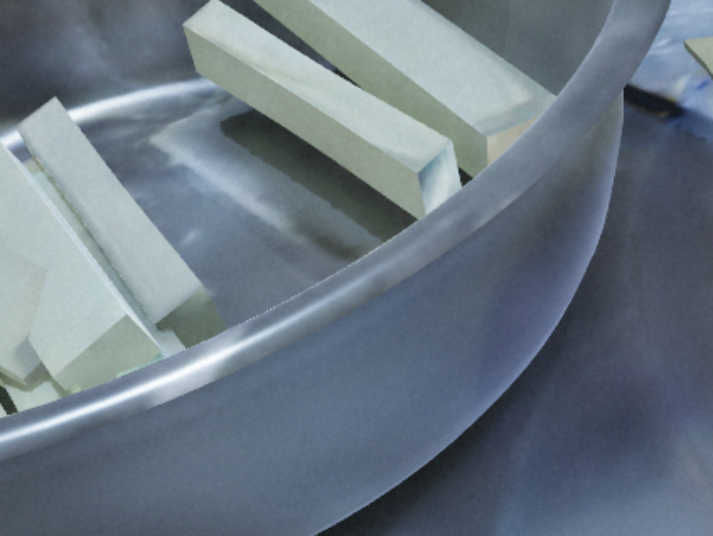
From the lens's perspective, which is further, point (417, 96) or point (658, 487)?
point (417, 96)

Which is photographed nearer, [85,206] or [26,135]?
[85,206]

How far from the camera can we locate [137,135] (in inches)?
16.93

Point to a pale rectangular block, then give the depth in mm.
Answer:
(83, 339), 333 mm

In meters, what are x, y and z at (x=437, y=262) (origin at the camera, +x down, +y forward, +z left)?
(-0.001, 0.268, -0.011)

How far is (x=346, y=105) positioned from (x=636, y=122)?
0.06 meters

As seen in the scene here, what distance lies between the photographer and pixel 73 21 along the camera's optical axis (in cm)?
44.9

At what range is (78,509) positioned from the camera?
0.875 feet

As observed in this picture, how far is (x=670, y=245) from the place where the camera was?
13.97 inches

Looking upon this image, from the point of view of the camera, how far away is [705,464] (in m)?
0.31

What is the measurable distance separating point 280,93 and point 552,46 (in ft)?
0.18

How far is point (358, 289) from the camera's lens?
0.25 metres

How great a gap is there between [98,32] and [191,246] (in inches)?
3.33

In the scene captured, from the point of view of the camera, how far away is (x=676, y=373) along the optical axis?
12.81 inches

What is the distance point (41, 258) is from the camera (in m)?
0.35

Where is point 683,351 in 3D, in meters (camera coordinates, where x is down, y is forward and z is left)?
(0.015, 0.330, -0.057)

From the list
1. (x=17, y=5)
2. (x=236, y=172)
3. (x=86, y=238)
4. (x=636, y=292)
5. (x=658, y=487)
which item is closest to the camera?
(x=658, y=487)

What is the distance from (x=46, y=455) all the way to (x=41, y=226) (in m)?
0.12
